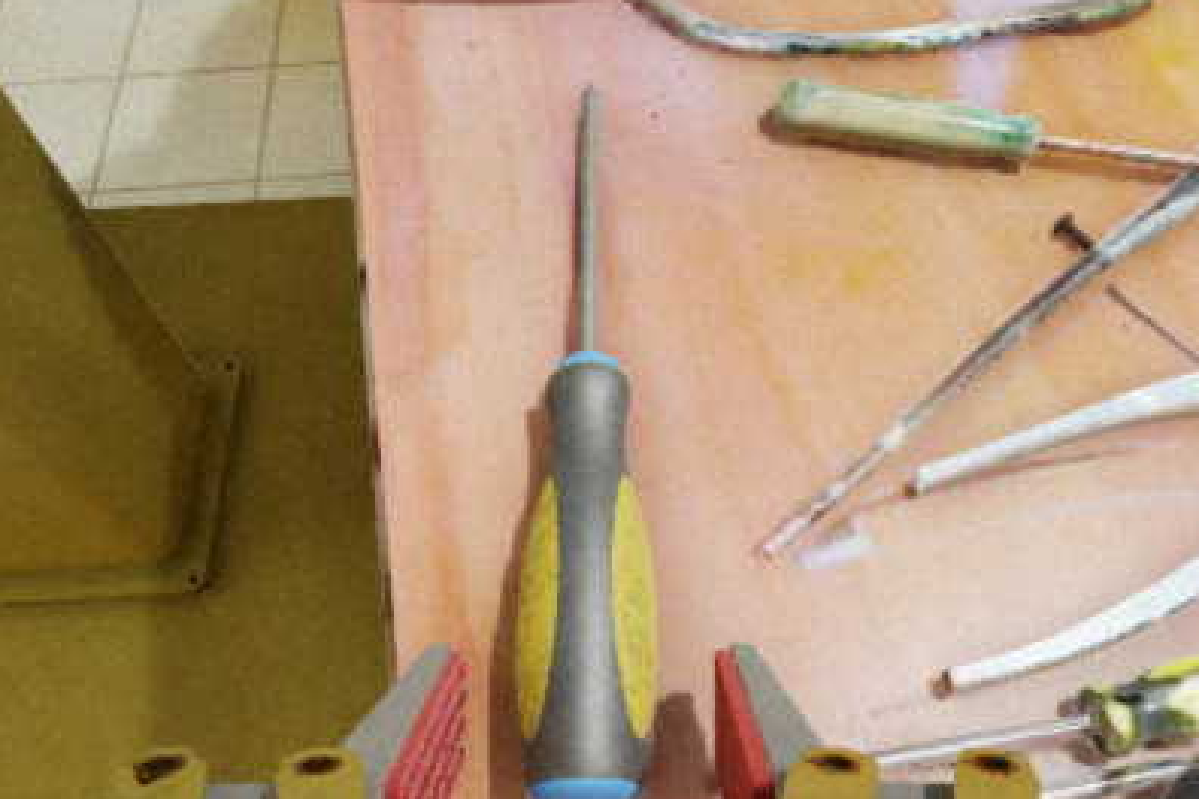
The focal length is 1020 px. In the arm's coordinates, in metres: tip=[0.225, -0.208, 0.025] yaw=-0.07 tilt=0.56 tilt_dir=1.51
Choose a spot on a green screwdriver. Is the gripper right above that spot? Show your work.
Green screwdriver: pixel (994, 131)
Going straight down, the gripper lands at: (593, 726)
Gap right in the picture ≈ 0.110 m
Gap up in the picture ≈ 0.152 m
Picture right, in the arm's axes = (cos(yaw), sin(yaw)) = (cos(-0.07), sin(-0.07)) = (0.998, -0.070)
Picture up, in the arm's axes = (-sin(yaw), cos(yaw)) = (0.070, 0.998)
Move = gap right * picture right + gap up * picture up = 0.110 * (0.998, -0.070) + 0.152 * (0.070, 0.998) = (0.120, 0.144) m
Target = tip + move = (0.225, -0.208) + (0.120, 0.144) = (0.345, -0.064) m
Distance to move = sqrt(0.120^2 + 0.144^2) = 0.187 m
Lined up (within 0.02 m)? 0.187 >= 0.02, so no
